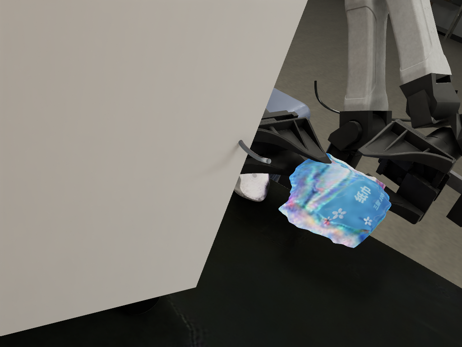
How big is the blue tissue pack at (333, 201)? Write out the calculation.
Actual span ~ 13.0 cm
Endpoints: (289, 178), (378, 224)
Apparent span = sqrt((378 - 289)**2 + (224 - 178)**2) = 100 px
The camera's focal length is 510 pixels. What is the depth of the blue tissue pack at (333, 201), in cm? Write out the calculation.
Distance = focal length * actual span / apparent span = 510 * 13.0 / 100 = 66.3 cm
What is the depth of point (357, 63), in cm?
87.8
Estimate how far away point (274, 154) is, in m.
0.761
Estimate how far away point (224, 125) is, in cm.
41.8
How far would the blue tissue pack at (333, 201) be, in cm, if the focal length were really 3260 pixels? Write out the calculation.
Distance = focal length * actual span / apparent span = 3260 * 13.0 / 100 = 423.8 cm
